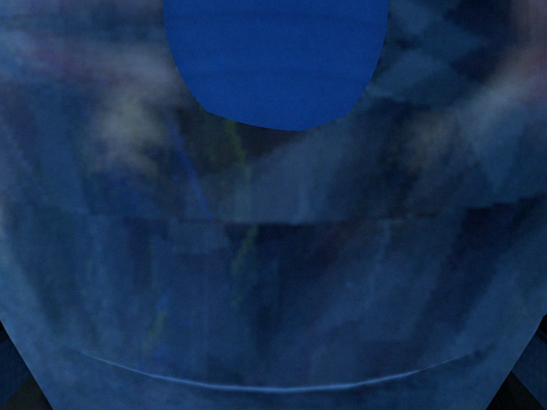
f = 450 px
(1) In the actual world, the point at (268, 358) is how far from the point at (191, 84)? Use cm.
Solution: 7.9cm
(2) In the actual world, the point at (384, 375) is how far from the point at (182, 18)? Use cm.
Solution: 8.0cm
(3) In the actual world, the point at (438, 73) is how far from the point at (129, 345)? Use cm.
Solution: 2.4cm
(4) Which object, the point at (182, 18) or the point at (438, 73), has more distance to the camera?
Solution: the point at (182, 18)
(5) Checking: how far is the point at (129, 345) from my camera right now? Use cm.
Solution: 2.9cm
